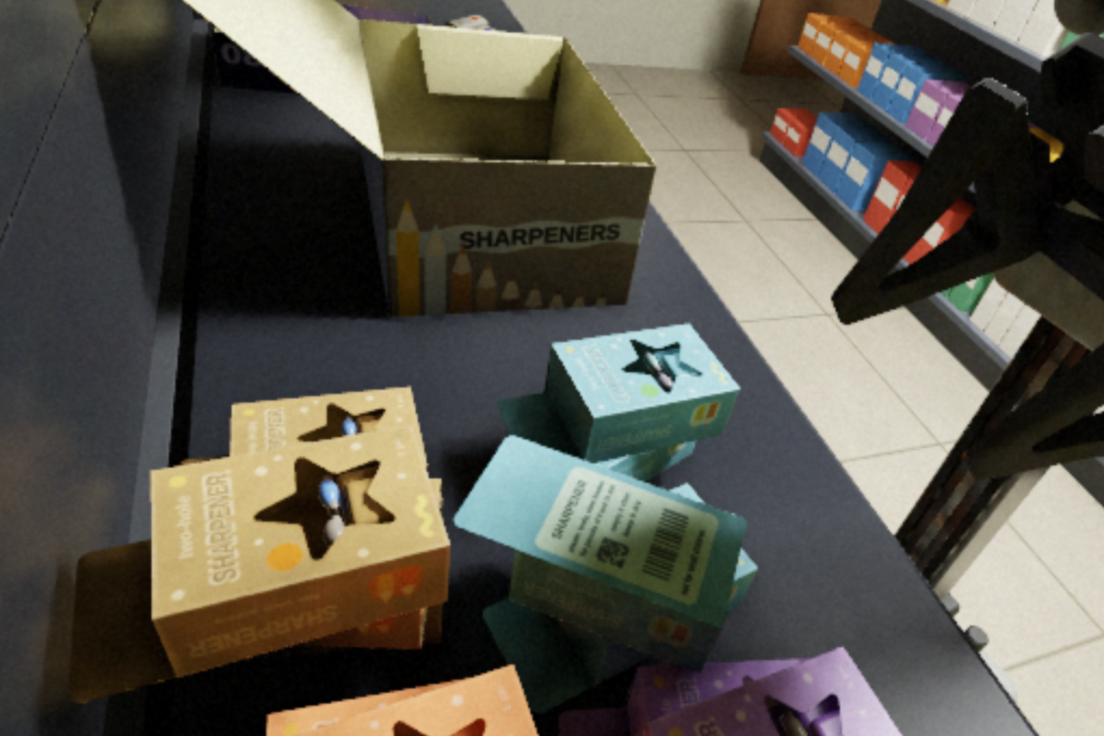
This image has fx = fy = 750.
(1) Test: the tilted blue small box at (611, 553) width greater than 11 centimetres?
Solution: no
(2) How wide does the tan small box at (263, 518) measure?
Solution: 5.9 centimetres
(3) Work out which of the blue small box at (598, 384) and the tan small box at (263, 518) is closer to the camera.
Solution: the tan small box
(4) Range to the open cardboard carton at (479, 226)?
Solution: 41.9 centimetres
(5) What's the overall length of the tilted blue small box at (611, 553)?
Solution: 10.1 centimetres
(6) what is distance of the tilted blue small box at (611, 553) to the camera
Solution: 26.7 centimetres
